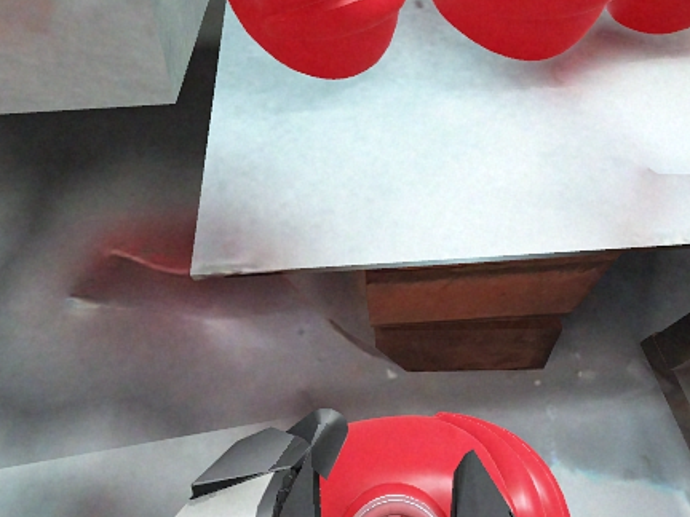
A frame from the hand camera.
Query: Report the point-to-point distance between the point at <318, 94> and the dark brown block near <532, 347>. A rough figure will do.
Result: 8 inches
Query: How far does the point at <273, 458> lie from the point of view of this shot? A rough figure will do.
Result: 3 inches
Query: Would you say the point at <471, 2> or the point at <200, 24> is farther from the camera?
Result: The point at <200, 24>
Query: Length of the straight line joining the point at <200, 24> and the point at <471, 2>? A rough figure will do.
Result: 13 inches
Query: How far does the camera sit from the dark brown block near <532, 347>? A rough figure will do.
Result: 11 inches
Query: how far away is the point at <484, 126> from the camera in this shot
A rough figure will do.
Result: 10 inches
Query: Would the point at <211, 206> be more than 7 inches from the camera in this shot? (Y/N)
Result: Y
